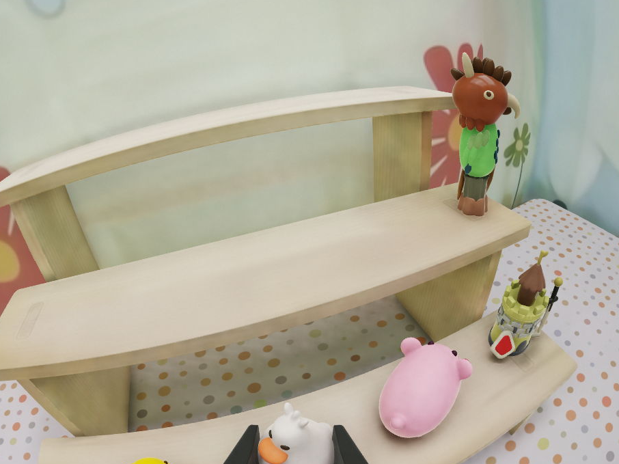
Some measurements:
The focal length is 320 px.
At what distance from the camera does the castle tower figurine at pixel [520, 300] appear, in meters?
0.138
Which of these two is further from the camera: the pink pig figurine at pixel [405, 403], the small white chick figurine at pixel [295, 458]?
pink pig figurine
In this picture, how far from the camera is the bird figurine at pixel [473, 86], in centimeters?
13.0
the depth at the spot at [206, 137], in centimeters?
14.1
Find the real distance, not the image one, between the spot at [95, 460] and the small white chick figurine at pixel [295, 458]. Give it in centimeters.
11.4
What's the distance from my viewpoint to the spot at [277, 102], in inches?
7.5
